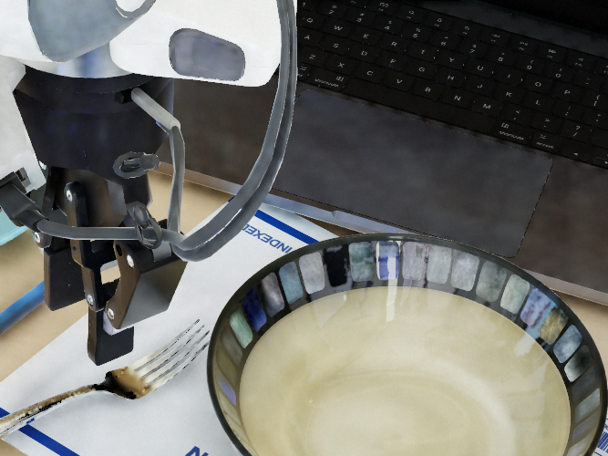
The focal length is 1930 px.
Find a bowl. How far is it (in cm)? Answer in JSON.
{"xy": [377, 397], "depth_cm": 100.7}
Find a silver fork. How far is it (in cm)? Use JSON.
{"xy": [118, 385], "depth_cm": 99.9}
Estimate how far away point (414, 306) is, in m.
1.027
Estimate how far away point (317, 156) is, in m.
1.141
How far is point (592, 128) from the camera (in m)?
1.193
